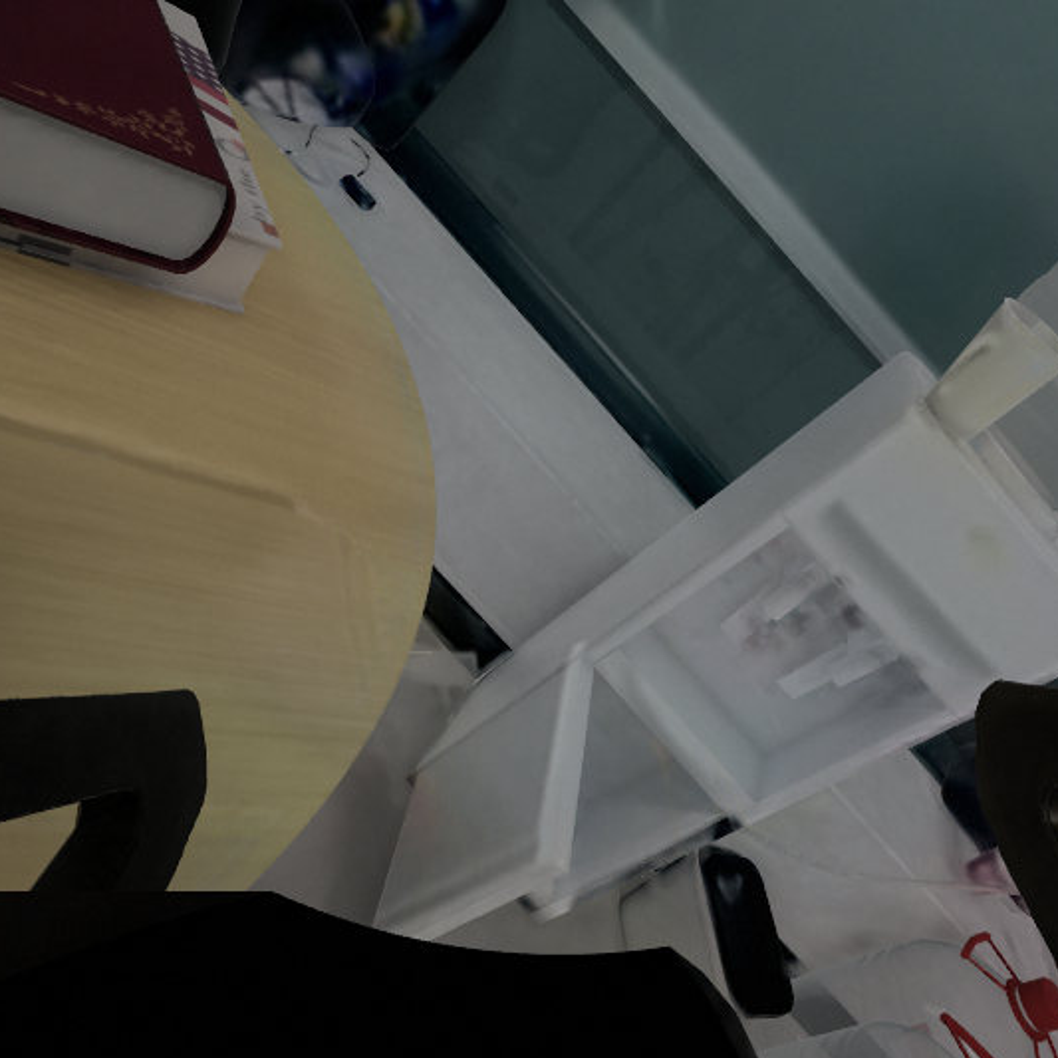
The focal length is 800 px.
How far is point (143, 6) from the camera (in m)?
0.286
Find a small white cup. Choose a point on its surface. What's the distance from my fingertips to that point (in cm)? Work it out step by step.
Where the fingertips would meet: at (590, 734), depth ≈ 9.7 cm
Small white cup: at (989, 384), depth ≈ 69.1 cm
Ahead = object depth − fingertip depth = 69.1 − 9.7 = 59.4 cm
Right of the fingertips ≈ 36.8 cm
Down from the fingertips ≈ -18.2 cm
Total distance = √(ahead² + right² + down²) = √(59.4² + 36.8² + (-18.2)²) = 72.2 cm
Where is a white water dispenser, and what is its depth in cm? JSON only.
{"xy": [796, 685], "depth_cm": 94.6}
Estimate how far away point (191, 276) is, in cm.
33.3
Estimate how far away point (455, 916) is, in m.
0.842
